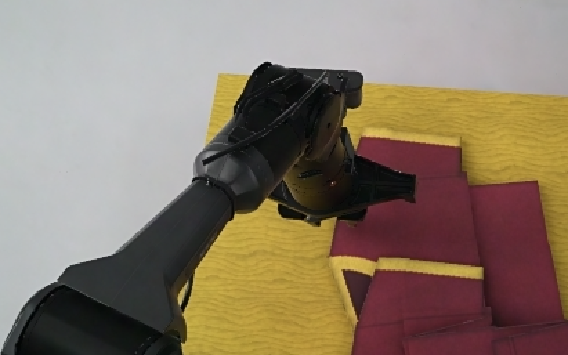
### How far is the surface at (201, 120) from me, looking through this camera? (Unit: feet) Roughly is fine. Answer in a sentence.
From the lens, the surface at (201, 120) is about 4 feet away.

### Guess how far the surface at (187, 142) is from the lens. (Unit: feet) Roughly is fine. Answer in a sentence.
Relative to the camera, the surface at (187, 142) sits at a depth of 4 feet.

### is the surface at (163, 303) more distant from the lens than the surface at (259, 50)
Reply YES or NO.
NO

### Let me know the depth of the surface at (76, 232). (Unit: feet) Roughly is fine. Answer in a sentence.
The surface at (76, 232) sits 4 feet from the camera.

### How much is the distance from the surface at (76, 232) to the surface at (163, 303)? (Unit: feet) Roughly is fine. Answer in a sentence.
The actual distance between the surface at (76, 232) and the surface at (163, 303) is close to 2 feet.

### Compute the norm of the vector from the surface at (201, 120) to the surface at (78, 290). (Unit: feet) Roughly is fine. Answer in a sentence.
Between the surface at (201, 120) and the surface at (78, 290), the distance is 2 feet.

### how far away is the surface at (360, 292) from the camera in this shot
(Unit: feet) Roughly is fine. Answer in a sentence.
In this image, the depth of the surface at (360, 292) is roughly 4 feet.

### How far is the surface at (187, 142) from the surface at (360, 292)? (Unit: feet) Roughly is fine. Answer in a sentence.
The real-world distance between the surface at (187, 142) and the surface at (360, 292) is approximately 1 foot.

